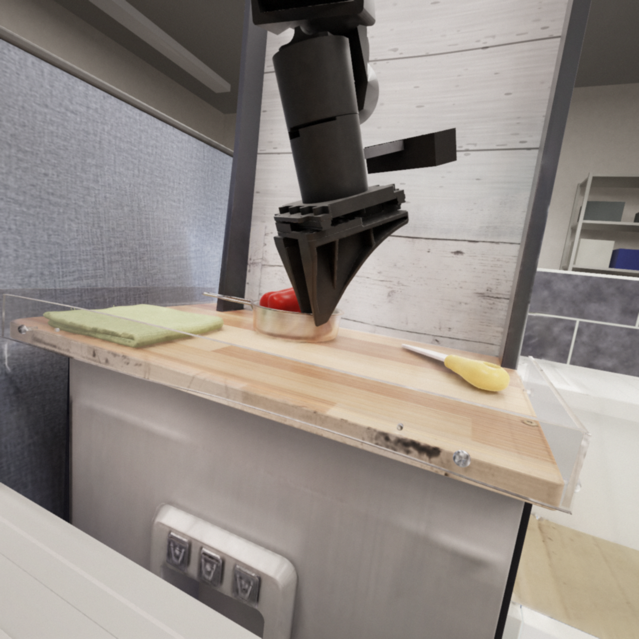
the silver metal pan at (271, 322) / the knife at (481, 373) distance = 185 mm.
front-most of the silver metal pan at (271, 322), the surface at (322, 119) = The surface at (322, 119).
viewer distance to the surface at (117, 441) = 280 mm.
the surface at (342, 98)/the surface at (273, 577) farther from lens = The surface at (342, 98).
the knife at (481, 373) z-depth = 240 mm.
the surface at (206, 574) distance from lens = 234 mm.
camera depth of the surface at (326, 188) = 272 mm.
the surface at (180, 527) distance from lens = 245 mm.
